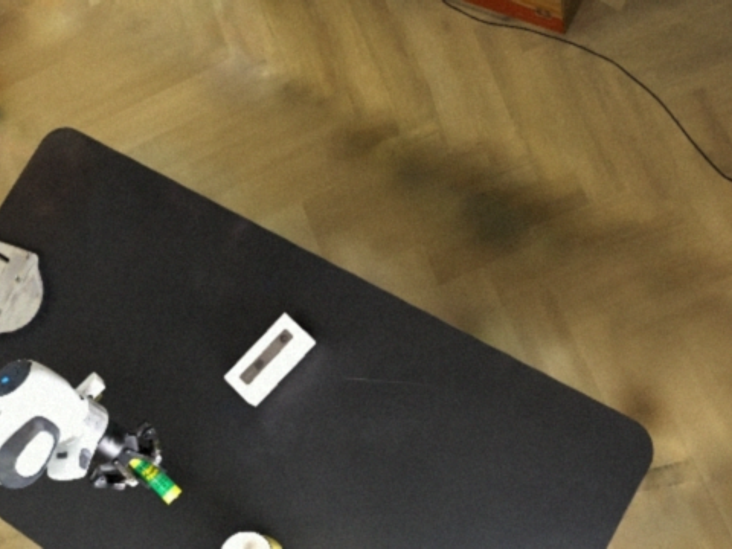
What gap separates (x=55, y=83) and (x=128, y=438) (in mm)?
1624

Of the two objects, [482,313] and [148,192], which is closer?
[148,192]

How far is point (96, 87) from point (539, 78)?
123.0 cm

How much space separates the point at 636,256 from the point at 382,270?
61.0 centimetres

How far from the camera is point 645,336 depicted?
8.104 feet

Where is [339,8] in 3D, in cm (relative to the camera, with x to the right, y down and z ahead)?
(-7.2, -71.9, 287.5)

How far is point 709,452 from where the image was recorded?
7.790ft

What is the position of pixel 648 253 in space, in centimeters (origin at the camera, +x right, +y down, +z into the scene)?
(66.2, -4.8, 251.8)

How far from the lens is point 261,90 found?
2862 millimetres

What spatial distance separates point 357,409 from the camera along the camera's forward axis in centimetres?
181.6

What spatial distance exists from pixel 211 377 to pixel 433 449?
41.9 centimetres

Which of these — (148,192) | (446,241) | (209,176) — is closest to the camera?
(148,192)

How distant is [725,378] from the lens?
2.41 meters

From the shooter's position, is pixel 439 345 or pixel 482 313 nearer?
pixel 439 345

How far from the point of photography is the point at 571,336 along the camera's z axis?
8.227ft

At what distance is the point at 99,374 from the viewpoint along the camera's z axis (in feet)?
6.35

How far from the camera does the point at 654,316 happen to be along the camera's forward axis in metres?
2.48
